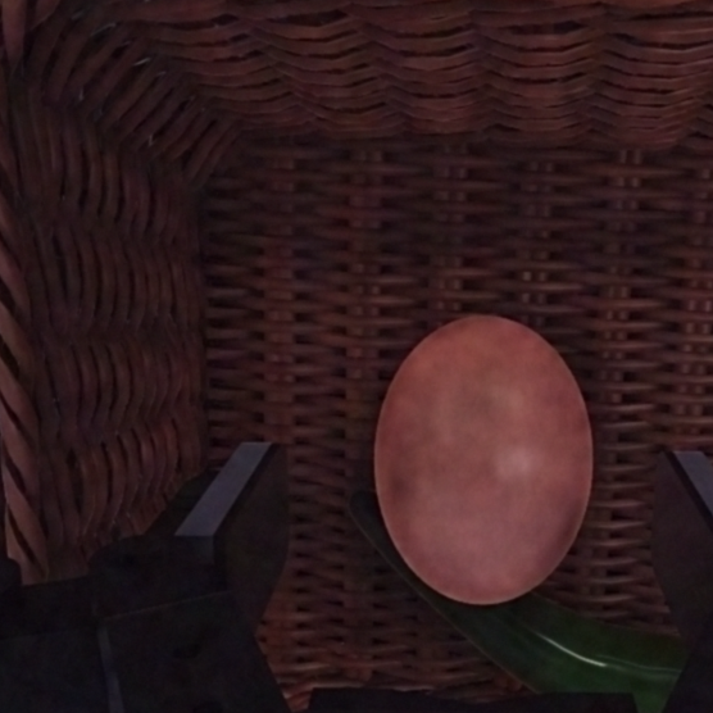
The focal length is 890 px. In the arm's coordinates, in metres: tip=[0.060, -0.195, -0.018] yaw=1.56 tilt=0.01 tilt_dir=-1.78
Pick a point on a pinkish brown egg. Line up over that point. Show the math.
Pinkish brown egg: at (516, 446)
Going straight down, the gripper lands at: (471, 490)
Offset right in the image ~ 0.007 m
Offset up in the image ~ 0.007 m
Image right, in the arm's axes = (cos(yaw), sin(yaw)) = (cos(1.56), sin(1.56)) = (0.011, 1.000)
Image up, in the arm's axes = (-sin(yaw), cos(yaw)) = (-1.000, 0.011)
Move = offset right * image right + offset up * image up = 0.007 * (0.011, 1.000) + 0.007 * (-1.000, 0.011) = (-0.007, 0.007) m
Goal = tip + move = (0.060, -0.195) + (-0.007, 0.007) = (0.053, -0.188) m
Distance to move = sqrt((-0.007)**2 + 0.007**2) = 0.010 m
Lined up to begin with (within 0.02 m)? 0.010 < 0.02, so yes
